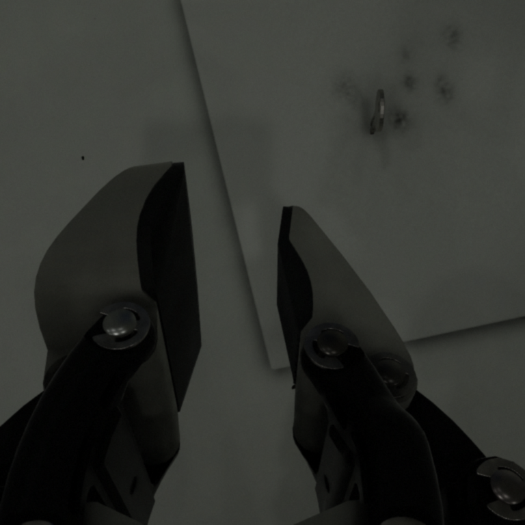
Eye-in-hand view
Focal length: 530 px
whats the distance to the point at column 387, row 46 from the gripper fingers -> Roughly 175mm.
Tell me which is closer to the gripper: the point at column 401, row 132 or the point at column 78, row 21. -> The point at column 401, row 132.
